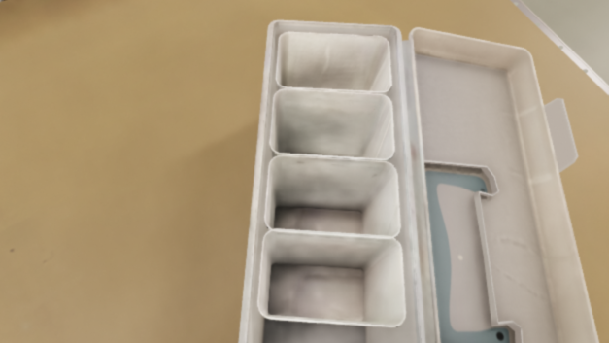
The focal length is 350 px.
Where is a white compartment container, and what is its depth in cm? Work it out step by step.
Position in the image: (318, 118)
Opposite edges: (271, 123), (394, 126)
Size in the image = √((394 − 271)² + (126 − 123)²) = 123 px
Physical size ≈ 9.3 cm
Depth = focal length × physical size / size in the image = 350 × 9.3 / 123 = 26.5 cm
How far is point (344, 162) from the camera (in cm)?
24.7
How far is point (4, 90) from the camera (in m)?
0.382
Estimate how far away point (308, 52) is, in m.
0.302
